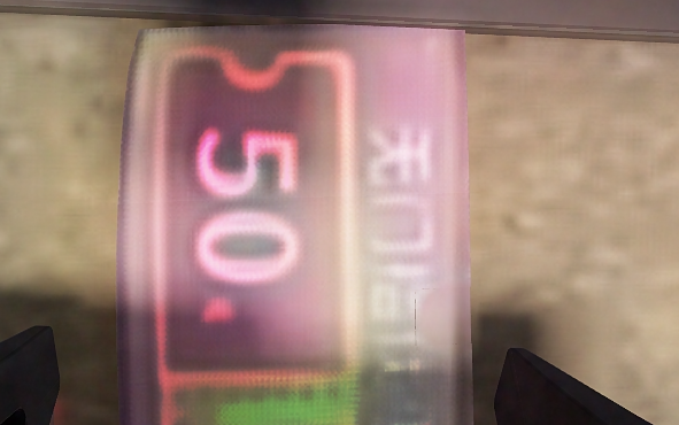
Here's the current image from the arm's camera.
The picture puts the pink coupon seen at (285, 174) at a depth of 12.9 cm.
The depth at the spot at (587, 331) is 13.8 cm.
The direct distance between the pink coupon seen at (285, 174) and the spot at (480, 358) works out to 5.7 cm.
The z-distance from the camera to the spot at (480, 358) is 13.6 cm.
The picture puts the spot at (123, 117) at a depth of 12.6 cm.
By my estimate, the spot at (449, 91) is 13.3 cm from the camera.
